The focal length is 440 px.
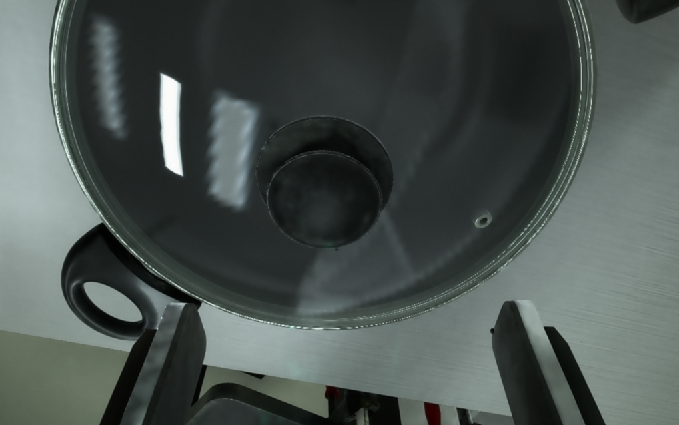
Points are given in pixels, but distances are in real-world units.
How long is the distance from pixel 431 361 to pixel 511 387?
382mm

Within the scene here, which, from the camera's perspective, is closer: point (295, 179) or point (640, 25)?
point (295, 179)

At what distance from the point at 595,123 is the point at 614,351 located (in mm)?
278

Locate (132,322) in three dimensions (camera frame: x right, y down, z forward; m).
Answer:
(-0.134, 0.071, 0.286)

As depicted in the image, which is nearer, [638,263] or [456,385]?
[638,263]

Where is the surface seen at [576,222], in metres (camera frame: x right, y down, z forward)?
(0.199, 0.008, 0.373)

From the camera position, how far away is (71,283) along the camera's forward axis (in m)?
0.26

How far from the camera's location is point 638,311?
0.43 meters

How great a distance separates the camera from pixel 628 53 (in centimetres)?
29.4

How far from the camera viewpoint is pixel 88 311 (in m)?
0.27

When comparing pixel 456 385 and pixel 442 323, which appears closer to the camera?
pixel 442 323

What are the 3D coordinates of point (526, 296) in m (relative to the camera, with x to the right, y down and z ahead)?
(0.178, 0.080, 0.422)

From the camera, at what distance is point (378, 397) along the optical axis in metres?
0.70

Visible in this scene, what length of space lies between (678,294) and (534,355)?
1.382 ft

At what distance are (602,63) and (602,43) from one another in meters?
0.01

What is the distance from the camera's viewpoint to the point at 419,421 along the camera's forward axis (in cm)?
163.1

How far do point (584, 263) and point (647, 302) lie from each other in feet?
0.30

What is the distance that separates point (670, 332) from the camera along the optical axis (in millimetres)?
453

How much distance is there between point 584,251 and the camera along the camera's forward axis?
39.1 centimetres

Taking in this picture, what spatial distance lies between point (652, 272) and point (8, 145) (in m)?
0.55

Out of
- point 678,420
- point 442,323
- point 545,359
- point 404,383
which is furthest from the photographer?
point 678,420

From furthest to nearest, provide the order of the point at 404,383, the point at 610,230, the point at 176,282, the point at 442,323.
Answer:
the point at 404,383 → the point at 442,323 → the point at 610,230 → the point at 176,282

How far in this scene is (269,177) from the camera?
19.0cm
